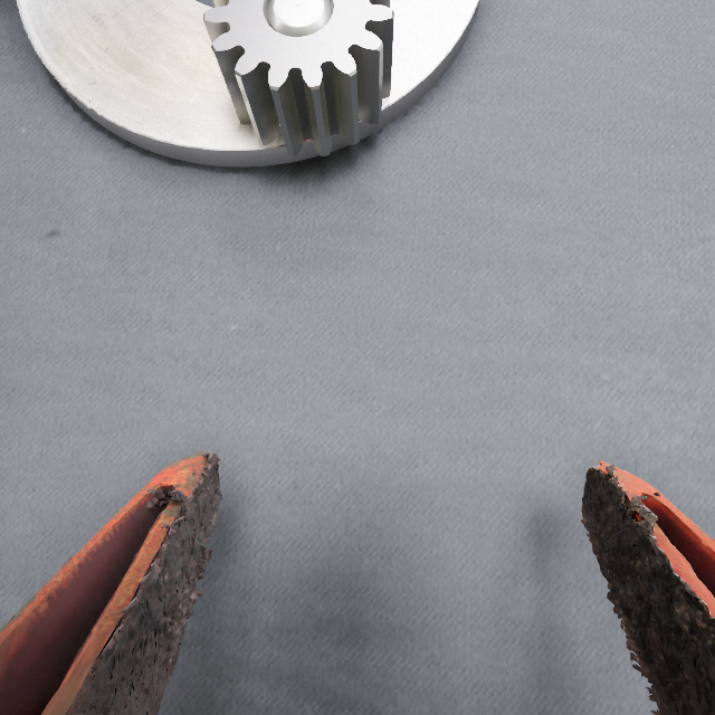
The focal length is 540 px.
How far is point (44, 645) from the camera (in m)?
0.065
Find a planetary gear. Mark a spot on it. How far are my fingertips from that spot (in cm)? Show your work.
Where the fingertips would meet: pixel (397, 502), depth ≈ 10.1 cm
Planetary gear: pixel (355, 51), depth ≈ 11.9 cm
Ahead = object depth - fingertip depth = 11.9 - 10.1 = 1.8 cm
Right of the fingertips ≈ -0.8 cm
Down from the fingertips ≈ -9.4 cm
Straight-line distance = √(ahead² + right² + down²) = √(1.8² + (-0.8)² + (-9.4)²) = 9.6 cm
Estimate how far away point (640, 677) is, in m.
0.119
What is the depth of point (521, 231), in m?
0.142
